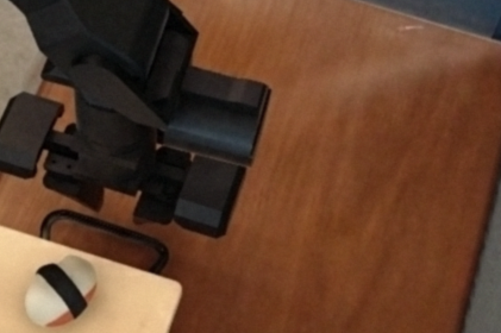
How wide do my fingers need to spread to hold the white toy sushi at column 70, row 281?
Answer: About 0.041 m.
Do you think the white toy sushi at column 70, row 281 or the drawer at column 93, row 222 is closer to the camera?
Answer: The white toy sushi.
